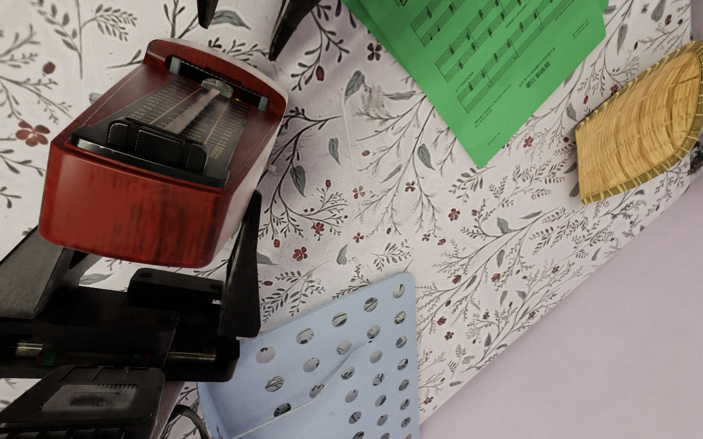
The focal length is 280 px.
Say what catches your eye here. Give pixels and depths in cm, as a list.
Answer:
- green music sheet (358, 11): 24.2 cm
- dark red metronome (149, 174): 6.8 cm
- light blue perforated panel (250, 400): 30.1 cm
- yellow brown woven mat (668, 91): 38.4 cm

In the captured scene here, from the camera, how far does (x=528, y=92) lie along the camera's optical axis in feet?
1.06

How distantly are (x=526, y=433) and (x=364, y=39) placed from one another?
0.60m

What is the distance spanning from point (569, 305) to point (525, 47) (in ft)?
1.54

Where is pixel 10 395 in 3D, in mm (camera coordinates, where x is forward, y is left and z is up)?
(272, 326, -169)

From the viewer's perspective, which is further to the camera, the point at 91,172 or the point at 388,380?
the point at 388,380

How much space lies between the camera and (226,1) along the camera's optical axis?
0.21 metres

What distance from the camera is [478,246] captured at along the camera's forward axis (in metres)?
0.40

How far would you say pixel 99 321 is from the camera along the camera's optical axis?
0.13m

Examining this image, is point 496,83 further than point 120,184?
Yes

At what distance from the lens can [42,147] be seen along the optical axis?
0.21 m

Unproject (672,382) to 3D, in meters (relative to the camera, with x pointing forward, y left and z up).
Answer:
(0.397, -0.448, -0.227)

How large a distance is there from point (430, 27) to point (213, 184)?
276mm

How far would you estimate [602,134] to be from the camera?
374 mm

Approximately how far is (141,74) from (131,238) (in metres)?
0.11

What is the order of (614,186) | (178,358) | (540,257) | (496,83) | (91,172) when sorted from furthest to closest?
(540,257) > (614,186) > (496,83) > (178,358) > (91,172)

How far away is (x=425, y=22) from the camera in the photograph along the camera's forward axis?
26.1cm

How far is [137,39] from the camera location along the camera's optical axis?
206 millimetres
